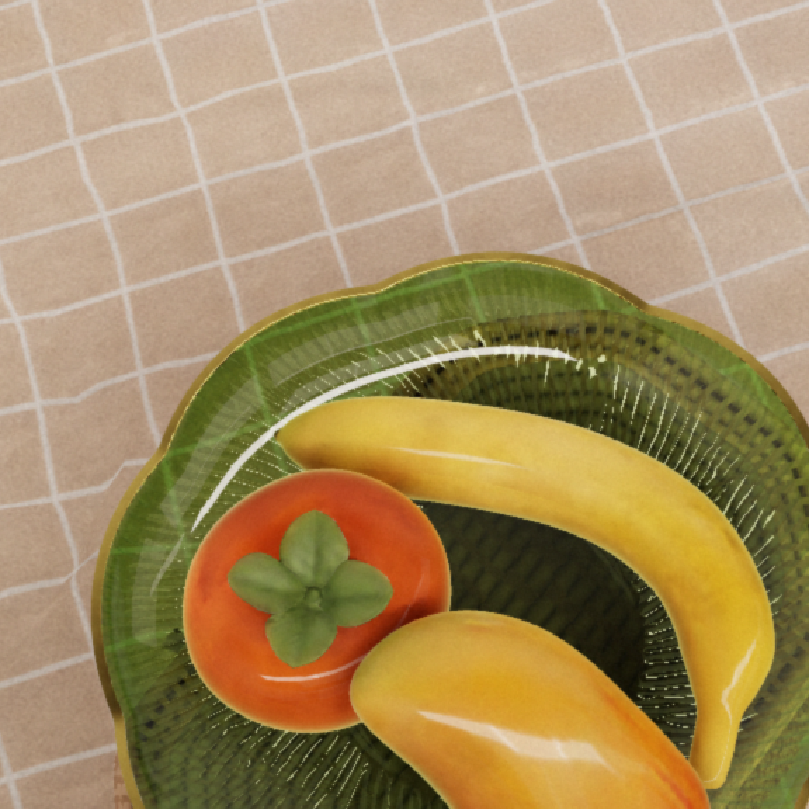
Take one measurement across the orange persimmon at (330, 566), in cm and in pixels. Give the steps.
Real size ≈ 8.6 cm
Edges: (224, 703), (393, 488)
Size in pixels = √((393 − 224)² + (703 − 488)²) = 273 px
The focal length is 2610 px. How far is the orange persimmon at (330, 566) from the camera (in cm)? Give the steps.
Distance = focal length × real size ÷ size in pixels = 2610 × 8.6 ÷ 273 = 82.2 cm
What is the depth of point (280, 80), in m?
1.136
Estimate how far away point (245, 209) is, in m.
1.112
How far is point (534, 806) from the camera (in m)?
0.777
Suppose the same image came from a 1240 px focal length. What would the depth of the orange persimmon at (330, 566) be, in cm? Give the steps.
Distance = focal length × real size ÷ size in pixels = 1240 × 8.6 ÷ 273 = 39.1 cm
